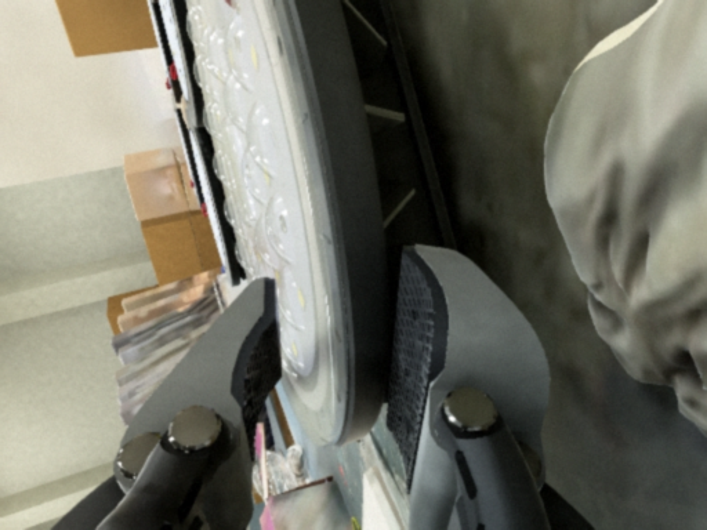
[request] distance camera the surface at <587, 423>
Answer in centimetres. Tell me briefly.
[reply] The surface at <587, 423> sits about 11.5 cm away.
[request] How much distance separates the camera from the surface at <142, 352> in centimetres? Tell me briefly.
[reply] 149.7 cm from the camera.
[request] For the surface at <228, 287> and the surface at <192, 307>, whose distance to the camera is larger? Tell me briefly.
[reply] The surface at <192, 307> is more distant.
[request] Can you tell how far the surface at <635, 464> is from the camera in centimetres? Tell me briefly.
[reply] Its depth is about 10.4 cm.
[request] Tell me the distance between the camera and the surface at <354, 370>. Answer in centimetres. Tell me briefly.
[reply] Estimated at 11.5 cm.
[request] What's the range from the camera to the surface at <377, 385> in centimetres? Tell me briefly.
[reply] Depth: 12.2 cm.
